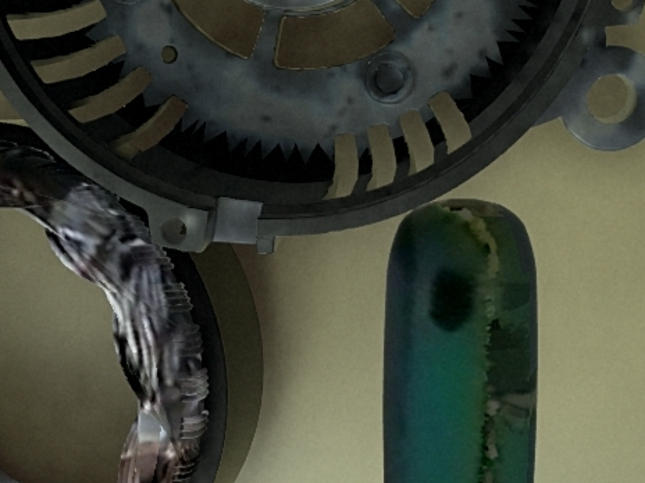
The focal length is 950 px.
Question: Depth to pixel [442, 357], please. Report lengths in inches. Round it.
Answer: approx. 5 in

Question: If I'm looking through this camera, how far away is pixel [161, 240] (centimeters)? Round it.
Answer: approx. 21 cm

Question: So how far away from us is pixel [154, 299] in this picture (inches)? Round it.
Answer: approx. 9 in

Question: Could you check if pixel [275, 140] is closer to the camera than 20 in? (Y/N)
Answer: Y

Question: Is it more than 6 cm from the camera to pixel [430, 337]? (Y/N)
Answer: Y

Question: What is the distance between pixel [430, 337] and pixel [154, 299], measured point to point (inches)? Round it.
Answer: approx. 4 in

